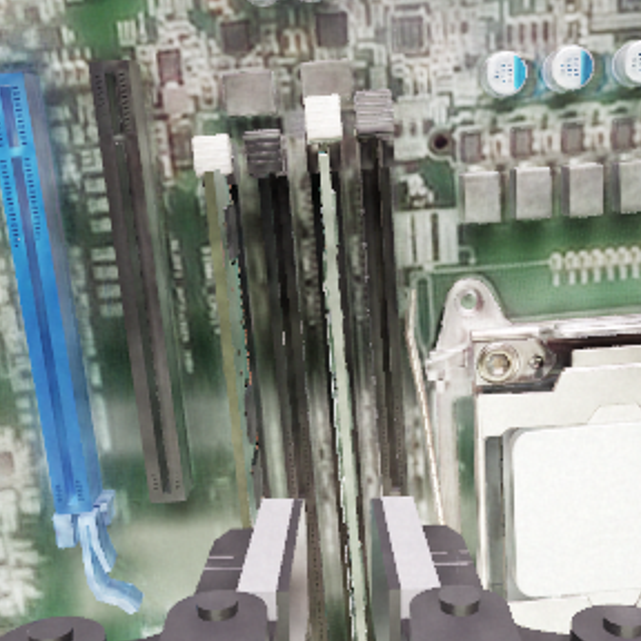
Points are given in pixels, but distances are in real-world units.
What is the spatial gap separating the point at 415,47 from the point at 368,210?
0.032 m

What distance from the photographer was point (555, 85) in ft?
0.614

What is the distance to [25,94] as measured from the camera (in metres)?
0.184

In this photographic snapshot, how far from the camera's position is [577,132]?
19.4 centimetres

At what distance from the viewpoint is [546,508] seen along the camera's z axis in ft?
0.658

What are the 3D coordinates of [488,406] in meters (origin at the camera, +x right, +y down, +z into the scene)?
(0.035, 0.018, 0.196)

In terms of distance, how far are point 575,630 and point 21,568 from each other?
0.481 feet

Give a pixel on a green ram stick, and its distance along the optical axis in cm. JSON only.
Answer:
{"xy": [350, 501], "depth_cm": 17.4}

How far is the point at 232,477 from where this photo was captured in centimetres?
20.8

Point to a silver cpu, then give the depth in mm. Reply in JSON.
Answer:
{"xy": [613, 499], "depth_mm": 200}

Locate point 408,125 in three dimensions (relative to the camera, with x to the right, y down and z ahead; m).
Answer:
(0.018, -0.039, 0.194)

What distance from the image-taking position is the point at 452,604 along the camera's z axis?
0.354 ft

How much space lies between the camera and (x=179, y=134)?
0.639 ft

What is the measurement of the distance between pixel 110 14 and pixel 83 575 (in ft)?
0.392

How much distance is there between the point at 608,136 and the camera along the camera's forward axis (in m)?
0.195
